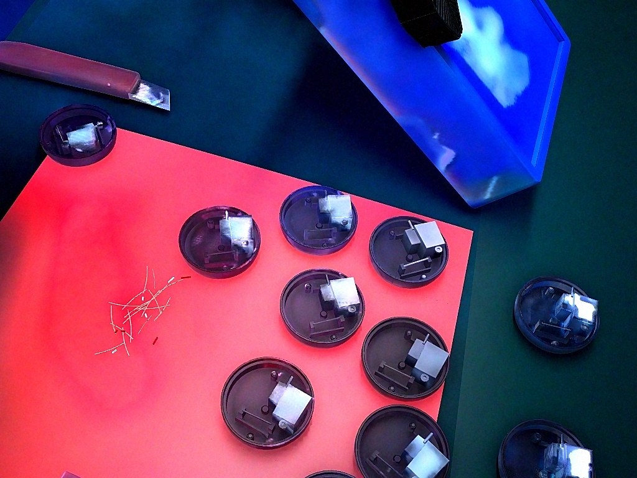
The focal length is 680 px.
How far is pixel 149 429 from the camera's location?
1.532 feet

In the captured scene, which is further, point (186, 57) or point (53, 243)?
point (186, 57)

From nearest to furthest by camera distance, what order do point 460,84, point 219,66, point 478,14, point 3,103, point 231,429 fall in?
1. point 231,429
2. point 460,84
3. point 478,14
4. point 3,103
5. point 219,66

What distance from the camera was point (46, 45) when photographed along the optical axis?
0.671 meters

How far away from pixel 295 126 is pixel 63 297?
0.843ft

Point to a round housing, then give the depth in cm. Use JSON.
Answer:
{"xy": [322, 320], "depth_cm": 51.6}

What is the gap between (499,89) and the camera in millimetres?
541

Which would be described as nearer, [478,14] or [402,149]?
[478,14]

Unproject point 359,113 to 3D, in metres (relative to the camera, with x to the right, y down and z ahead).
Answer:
(0.040, -0.120, 0.652)

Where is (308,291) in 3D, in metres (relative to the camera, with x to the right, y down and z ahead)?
(-0.007, 0.041, 0.527)

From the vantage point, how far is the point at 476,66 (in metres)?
0.523

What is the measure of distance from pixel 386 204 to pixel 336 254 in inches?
2.82

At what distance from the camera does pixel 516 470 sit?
0.467 metres

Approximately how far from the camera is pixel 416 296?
21.32 inches

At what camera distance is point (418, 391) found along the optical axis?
0.490 metres

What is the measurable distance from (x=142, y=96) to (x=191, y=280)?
198mm

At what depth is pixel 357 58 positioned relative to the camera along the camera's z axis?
50.1 cm

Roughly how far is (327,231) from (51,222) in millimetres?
224
